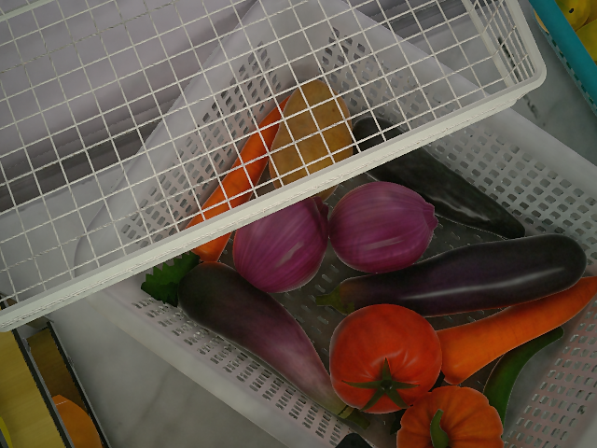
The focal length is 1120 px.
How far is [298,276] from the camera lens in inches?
30.70

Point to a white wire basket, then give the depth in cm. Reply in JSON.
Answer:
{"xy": [104, 272], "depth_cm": 43.7}

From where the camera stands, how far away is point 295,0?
755mm

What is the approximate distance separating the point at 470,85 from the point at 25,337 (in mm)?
366

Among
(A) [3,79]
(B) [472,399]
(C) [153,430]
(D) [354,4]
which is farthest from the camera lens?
(D) [354,4]

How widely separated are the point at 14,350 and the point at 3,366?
11 mm

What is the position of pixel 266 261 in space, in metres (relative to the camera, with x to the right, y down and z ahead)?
(-0.022, 0.026, 0.770)

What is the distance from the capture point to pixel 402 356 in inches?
29.46

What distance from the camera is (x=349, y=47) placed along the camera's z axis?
2.541ft

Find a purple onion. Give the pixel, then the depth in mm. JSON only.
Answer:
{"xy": [390, 221], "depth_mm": 767}

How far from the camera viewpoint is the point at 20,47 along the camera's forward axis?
2.174 feet

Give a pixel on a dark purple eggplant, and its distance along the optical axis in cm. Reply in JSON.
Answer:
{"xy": [560, 263], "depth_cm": 77.9}

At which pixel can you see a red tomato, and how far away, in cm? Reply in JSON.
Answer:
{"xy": [393, 375], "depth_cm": 75.5}

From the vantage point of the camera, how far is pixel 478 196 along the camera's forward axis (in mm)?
814

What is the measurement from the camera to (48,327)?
0.817 meters

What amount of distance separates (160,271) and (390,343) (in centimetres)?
16.9

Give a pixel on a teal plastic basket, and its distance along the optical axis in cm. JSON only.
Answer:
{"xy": [573, 49], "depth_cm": 75.4}

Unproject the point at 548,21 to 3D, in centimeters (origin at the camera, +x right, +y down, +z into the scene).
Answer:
(17.1, -13.8, 75.9)

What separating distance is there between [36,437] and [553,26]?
42.9 centimetres

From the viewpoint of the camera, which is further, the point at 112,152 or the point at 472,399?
the point at 112,152

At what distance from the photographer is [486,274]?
2.562ft

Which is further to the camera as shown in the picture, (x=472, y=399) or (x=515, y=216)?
(x=515, y=216)
